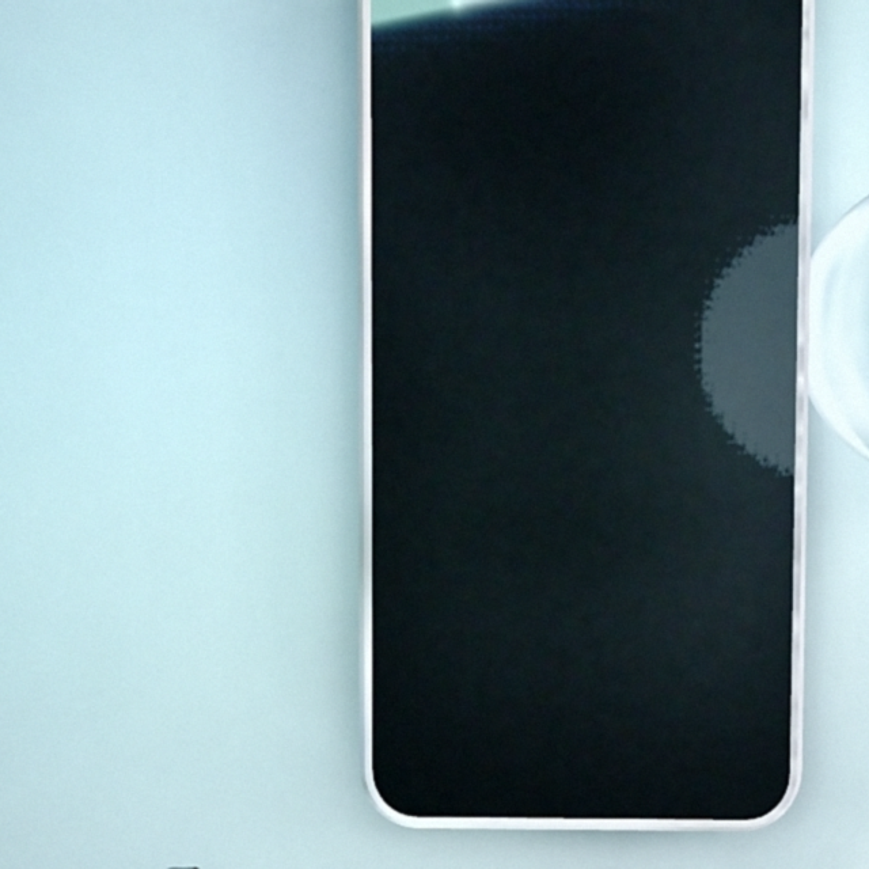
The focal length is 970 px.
Operator: Sideways and up-down adjustment to point the claw at the phone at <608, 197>? [mm] Answer in a sentence.
Robot: Move the gripper 7 mm to the right and 66 mm up.
Operator: Distance from the end of the fingers to point <649, 751>, please. [mm] Tell me briefly.
Robot: 31 mm, roughly.
Operator: Is point <481, 511> to the gripper's left or to its right? Tell me briefly.
Robot: Left, that's it.
Operator: As the gripper's camera sees it, which way, up or down, to aim at point <535, 333>? Tell me briefly.
Robot: In the picture, up.
Operator: What distance along the pointing axis separates the jaws from the phone? [mm] Tell me briefly.
Robot: 61 mm from the fingertips.
Operator: Give the up/down error between the gripper's forward axis and point <481, 511>, measured in the wrist camera view. [mm] Answer in a sentence.
Robot: Point <481, 511> is 19 mm up.
Operator: How far does the hand need to go straight ahead to be even with point <481, 511>? [mm] Tell me briefly.
Robot: 38 mm more.
